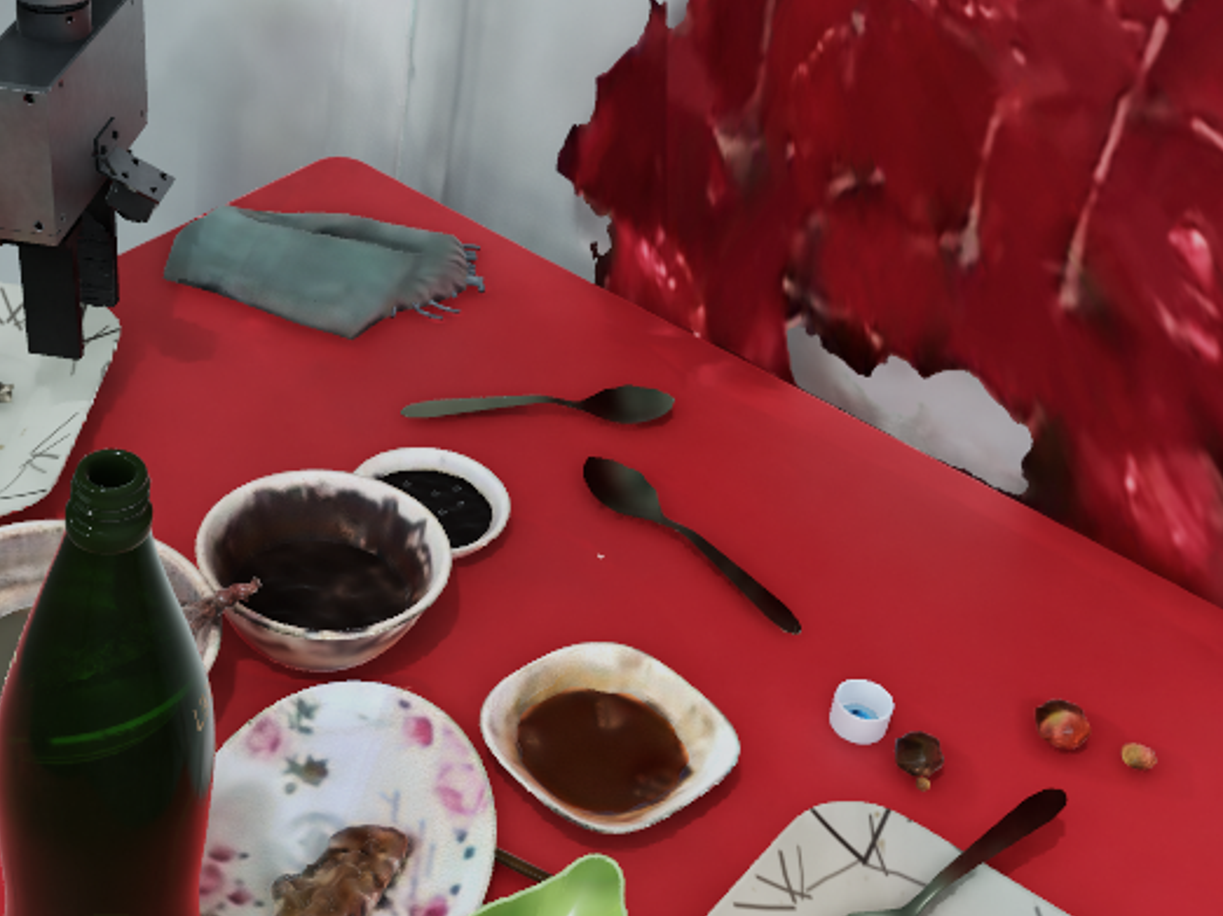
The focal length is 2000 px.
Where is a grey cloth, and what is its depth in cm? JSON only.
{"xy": [263, 247], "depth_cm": 127.6}
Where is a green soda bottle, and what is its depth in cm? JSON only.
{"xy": [139, 832], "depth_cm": 70.9}
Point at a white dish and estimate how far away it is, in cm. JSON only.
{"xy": [638, 727], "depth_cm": 98.6}
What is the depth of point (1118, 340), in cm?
110.1
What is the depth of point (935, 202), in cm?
113.2
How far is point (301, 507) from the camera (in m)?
1.052
